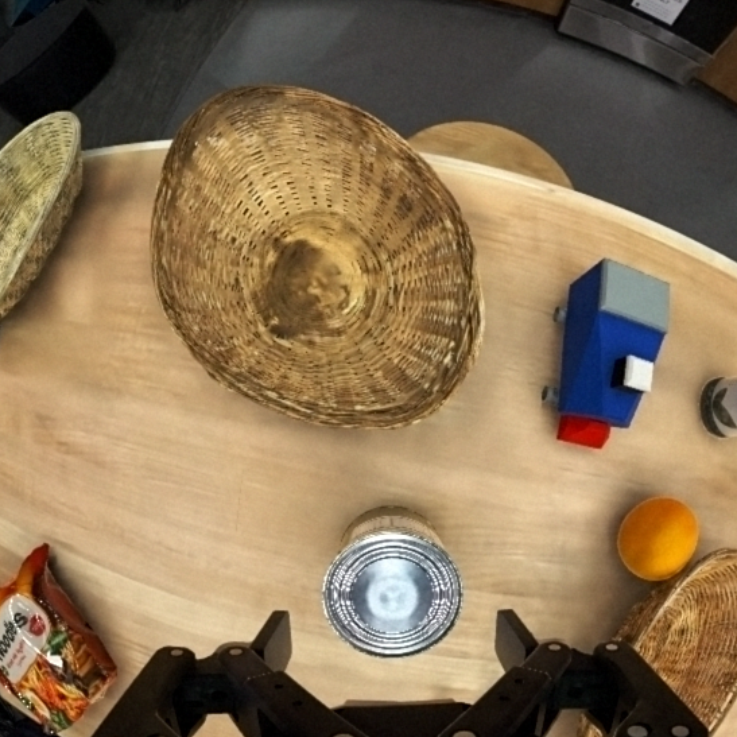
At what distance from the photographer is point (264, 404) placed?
20.0 cm

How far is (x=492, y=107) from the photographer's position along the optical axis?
1444 millimetres

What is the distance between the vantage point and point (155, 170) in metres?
0.303

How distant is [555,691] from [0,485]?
431 millimetres

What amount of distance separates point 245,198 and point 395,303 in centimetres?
12.9

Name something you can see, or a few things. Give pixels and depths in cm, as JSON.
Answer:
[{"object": "blue toy vehicle", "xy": [611, 338], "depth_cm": 20.5}, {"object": "orange noodle bag", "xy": [39, 615], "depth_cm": 21.4}, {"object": "tin can", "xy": [399, 561], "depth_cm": 17.7}, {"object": "brown basket", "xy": [694, 679], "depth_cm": 19.9}]

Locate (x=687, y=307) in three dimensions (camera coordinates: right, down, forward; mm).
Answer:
(253, -58, 266)

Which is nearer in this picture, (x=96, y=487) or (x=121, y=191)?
(x=96, y=487)

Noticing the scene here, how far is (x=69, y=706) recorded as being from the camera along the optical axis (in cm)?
19.3

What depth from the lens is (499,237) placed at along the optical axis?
0.278 meters

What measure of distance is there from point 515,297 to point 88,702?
1.485 feet

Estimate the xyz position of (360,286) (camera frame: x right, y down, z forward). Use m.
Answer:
(-0.005, -0.054, 0.270)

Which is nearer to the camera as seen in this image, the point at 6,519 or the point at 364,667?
the point at 364,667

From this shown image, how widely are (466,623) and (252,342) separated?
23.3 cm

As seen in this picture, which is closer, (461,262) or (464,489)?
(461,262)

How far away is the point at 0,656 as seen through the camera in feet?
0.656

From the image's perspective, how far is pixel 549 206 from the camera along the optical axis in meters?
0.282

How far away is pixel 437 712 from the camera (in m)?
0.077
